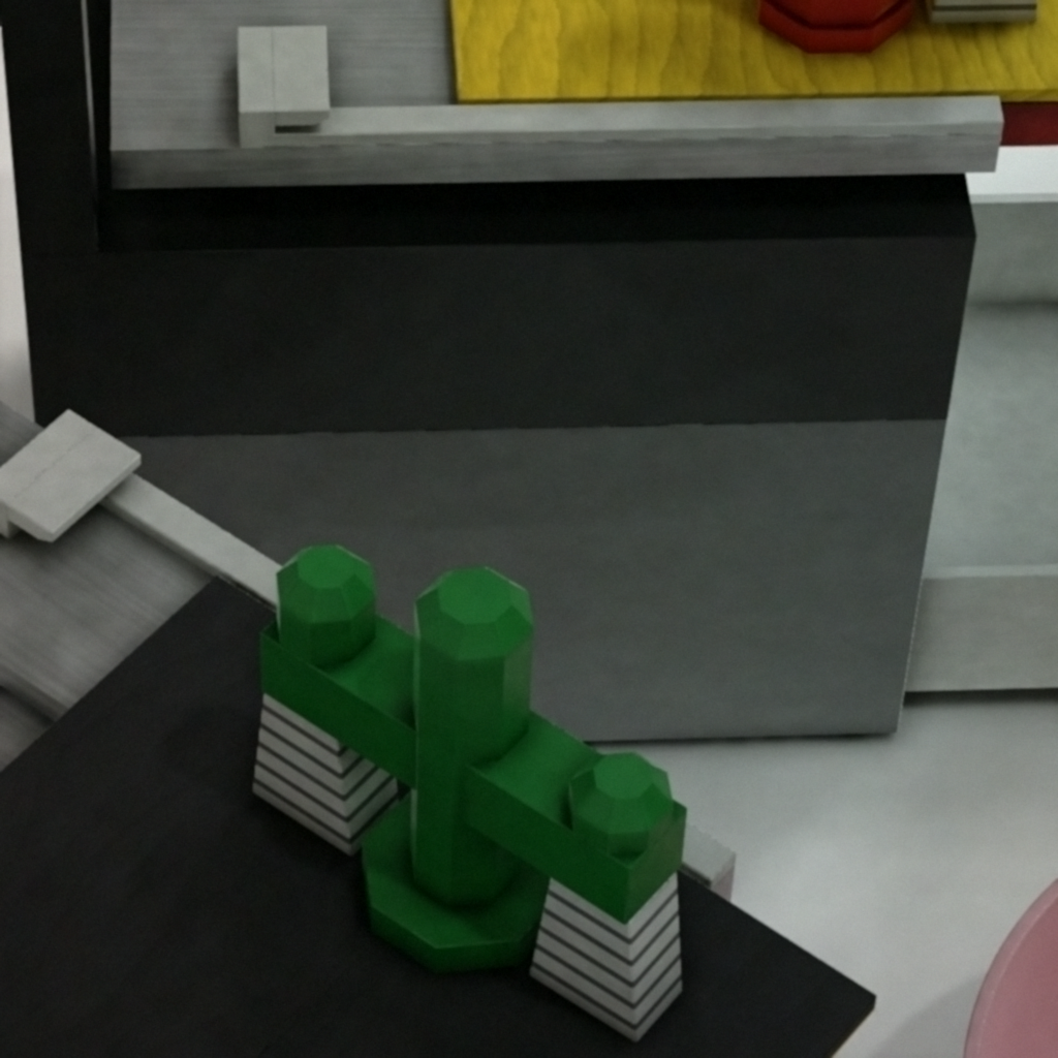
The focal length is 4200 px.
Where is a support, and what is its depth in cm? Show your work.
Pixel: (645, 955)
Edges: (532, 962), (679, 955)
Apparent span = √((679 − 532)² + (962 − 955)²) = 147 px
Actual span ≈ 2.2 cm
Depth = focal length × actual span ÷ apparent span = 4200 × 2.2 ÷ 147 = 62.9 cm
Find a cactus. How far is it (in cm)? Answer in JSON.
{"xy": [597, 814], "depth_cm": 58.9}
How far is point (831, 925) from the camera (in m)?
0.85
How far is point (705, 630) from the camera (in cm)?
85.1
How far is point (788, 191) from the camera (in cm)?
77.4
